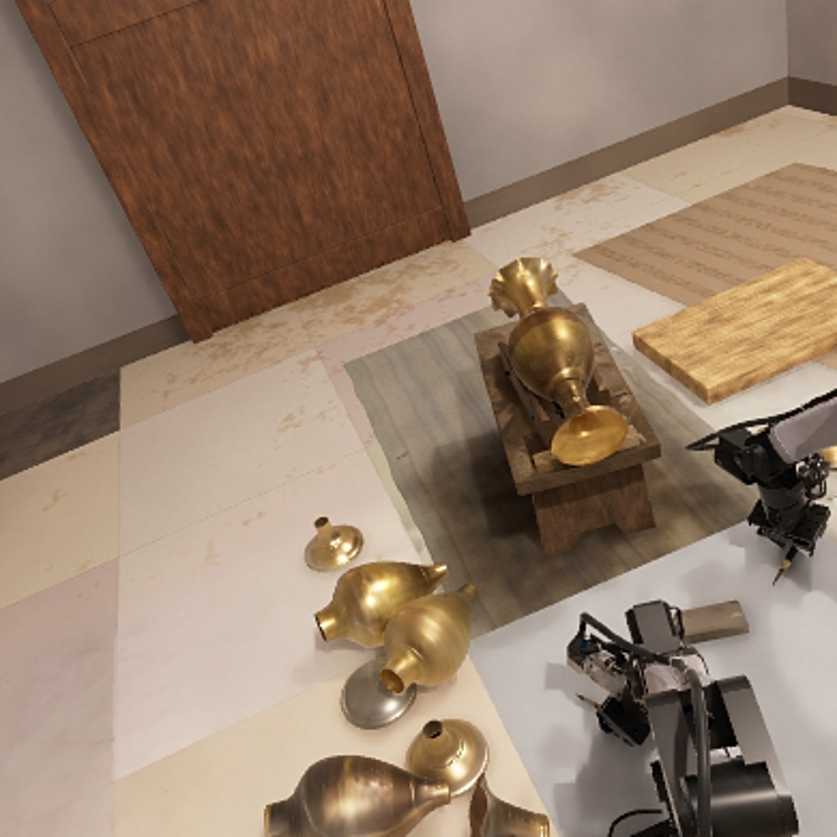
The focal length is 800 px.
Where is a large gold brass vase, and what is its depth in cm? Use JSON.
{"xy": [559, 348], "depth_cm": 124.0}
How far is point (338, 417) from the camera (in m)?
2.00
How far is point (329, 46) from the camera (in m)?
2.30
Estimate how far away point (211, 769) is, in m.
1.26
